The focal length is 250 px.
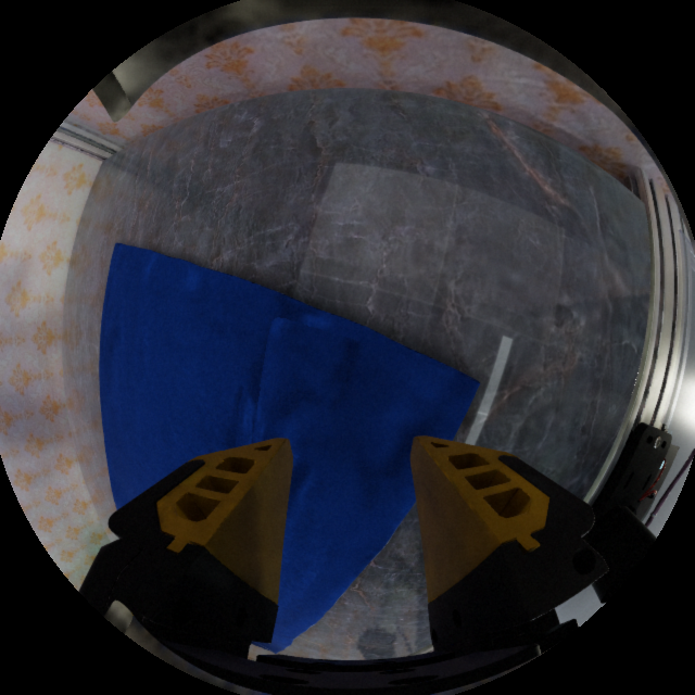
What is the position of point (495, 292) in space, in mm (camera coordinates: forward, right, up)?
(110, 76, 28)

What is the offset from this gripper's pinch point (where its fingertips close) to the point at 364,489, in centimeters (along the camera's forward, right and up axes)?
(3.3, 0.8, -4.0)

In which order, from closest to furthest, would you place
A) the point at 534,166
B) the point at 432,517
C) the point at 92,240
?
the point at 432,517, the point at 534,166, the point at 92,240

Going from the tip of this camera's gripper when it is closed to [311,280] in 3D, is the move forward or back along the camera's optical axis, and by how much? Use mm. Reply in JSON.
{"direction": "forward", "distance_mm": 37}

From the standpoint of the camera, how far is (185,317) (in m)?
0.143

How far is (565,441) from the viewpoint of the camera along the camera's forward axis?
0.346 feet

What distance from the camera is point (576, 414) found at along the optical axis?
0.338ft

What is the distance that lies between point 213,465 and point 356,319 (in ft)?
0.304

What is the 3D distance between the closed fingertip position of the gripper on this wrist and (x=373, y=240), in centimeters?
10.0

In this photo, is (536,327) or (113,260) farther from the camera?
(113,260)

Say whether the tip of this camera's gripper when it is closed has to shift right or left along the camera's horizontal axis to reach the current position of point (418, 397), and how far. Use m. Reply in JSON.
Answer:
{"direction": "right", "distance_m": 0.032}

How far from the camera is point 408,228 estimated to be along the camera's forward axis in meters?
0.117

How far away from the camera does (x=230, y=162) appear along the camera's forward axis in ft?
0.442

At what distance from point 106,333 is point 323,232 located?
242mm

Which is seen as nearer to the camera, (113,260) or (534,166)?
(534,166)

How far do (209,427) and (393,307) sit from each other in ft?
0.461

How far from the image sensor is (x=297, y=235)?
0.423 ft

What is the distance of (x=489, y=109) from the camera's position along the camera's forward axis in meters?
0.121

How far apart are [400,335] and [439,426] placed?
0.164ft

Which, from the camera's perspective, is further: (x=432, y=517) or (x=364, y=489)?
(x=364, y=489)

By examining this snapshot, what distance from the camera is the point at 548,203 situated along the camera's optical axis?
0.317 feet

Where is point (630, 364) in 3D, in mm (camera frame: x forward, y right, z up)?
(90, 191, -11)

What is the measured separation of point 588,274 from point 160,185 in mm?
340

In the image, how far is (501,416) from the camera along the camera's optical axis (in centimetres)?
11.4

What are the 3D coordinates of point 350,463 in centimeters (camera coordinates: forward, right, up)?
(12.6, 0.1, -6.3)

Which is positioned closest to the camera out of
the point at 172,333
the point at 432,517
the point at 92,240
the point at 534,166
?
the point at 432,517

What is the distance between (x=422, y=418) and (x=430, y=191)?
4.70 inches
